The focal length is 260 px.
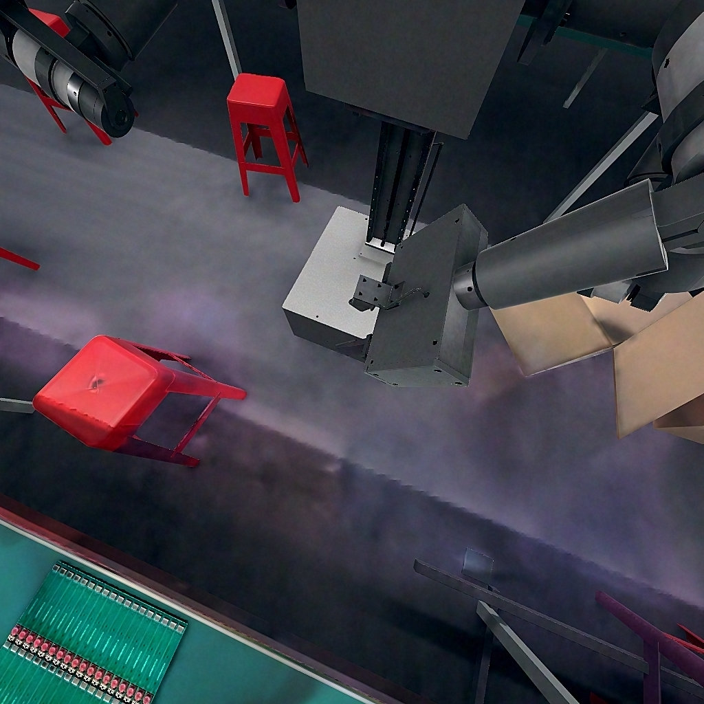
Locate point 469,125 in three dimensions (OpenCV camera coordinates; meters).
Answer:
(0.182, -0.349, 0.399)

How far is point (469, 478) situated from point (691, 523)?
0.96 m

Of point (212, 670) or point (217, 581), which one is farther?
point (217, 581)

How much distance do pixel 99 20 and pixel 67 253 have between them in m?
1.59

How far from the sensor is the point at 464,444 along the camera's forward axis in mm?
1175

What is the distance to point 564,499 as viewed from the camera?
1119 mm

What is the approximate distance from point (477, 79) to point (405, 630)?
59.71 inches

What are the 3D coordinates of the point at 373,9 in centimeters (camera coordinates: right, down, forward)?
(2.8, -44.0, 33.2)

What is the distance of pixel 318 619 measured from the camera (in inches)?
37.37

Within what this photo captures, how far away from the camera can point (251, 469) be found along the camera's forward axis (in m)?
1.10

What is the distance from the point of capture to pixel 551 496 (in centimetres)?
112.1

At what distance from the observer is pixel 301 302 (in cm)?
101.1

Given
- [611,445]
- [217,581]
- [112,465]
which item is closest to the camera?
[217,581]

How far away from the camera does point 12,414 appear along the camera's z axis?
3.706ft

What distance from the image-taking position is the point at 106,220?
149.2 centimetres

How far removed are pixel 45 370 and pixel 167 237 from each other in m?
0.87

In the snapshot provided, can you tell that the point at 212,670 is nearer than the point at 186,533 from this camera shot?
Yes
